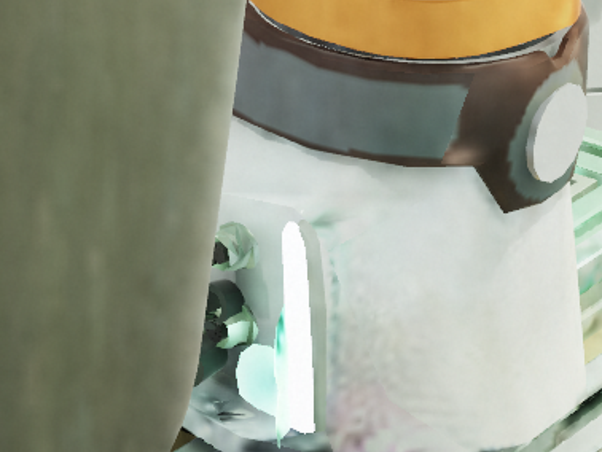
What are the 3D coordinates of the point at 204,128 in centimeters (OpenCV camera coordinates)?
(-1.3, -1.4, 46.1)

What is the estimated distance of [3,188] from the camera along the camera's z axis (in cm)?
42.1

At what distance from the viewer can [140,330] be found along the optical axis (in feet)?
1.519

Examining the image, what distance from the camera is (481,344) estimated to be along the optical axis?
1113 millimetres

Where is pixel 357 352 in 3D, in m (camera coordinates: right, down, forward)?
(0.019, 0.042, 1.101)

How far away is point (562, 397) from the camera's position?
1.147 m

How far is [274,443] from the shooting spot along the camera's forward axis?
1.105 meters

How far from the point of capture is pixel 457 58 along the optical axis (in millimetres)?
1071

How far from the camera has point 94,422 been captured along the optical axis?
0.461 meters

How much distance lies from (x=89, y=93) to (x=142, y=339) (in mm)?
52

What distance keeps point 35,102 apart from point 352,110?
2.166 ft

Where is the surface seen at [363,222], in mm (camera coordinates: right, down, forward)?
(21, -1, 1087)

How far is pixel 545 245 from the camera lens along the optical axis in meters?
1.121

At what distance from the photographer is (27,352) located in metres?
0.440
